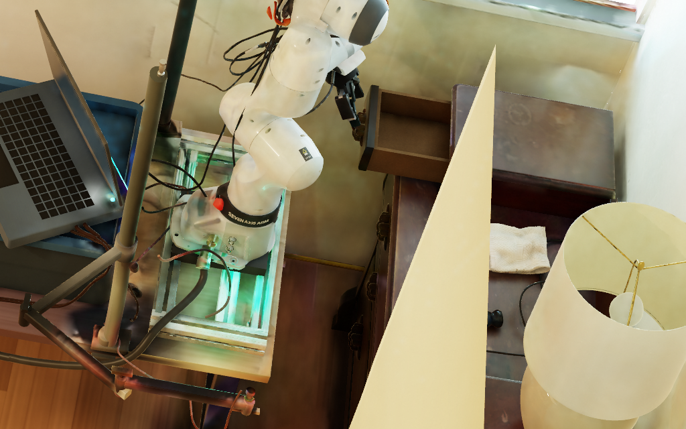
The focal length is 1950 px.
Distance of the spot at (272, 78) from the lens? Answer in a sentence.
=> From where the picture was taken, the spot at (272, 78) is about 3.68 m away.
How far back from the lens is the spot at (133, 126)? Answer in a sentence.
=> The depth of the spot at (133, 126) is 4.07 m.
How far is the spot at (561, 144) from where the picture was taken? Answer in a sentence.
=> The camera sees the spot at (561, 144) at a depth of 4.32 m.
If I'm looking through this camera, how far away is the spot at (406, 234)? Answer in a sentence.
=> The distance between the camera and the spot at (406, 234) comes out to 4.24 m.
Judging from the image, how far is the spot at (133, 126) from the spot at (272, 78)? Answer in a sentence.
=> A straight line from the spot at (133, 126) to the spot at (272, 78) would be 0.50 m long.
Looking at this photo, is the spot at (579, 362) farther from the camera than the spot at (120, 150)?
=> no
